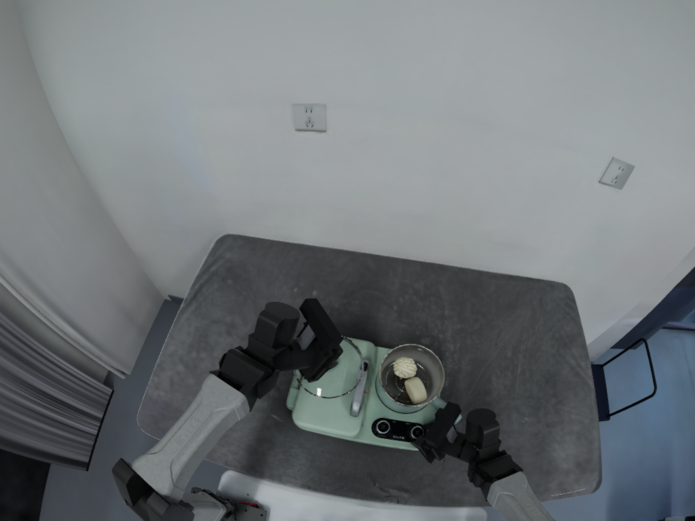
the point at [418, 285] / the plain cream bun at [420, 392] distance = 411 mm
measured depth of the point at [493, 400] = 772 mm
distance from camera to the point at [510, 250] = 972 mm
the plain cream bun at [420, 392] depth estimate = 674 mm
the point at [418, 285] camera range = 1014 mm
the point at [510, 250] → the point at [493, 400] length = 494 mm
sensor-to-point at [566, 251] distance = 916 mm
